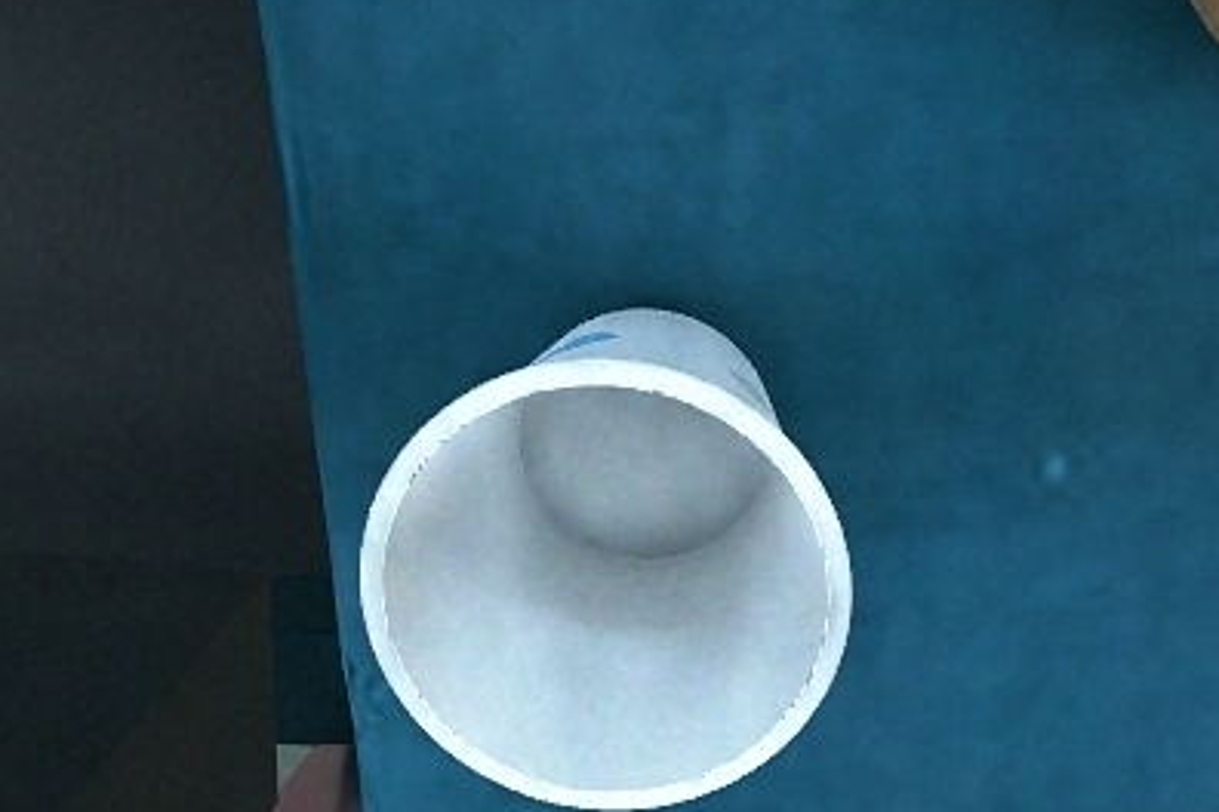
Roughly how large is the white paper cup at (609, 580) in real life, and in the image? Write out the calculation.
Physical size ≈ 7.3 cm
Endpoints: (403, 702), (807, 464)
Apparent size = √((807 - 403)² + (702 - 464)²) = 469 px
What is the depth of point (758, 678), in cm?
21.7
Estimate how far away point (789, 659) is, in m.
0.211
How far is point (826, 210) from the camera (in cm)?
25.7
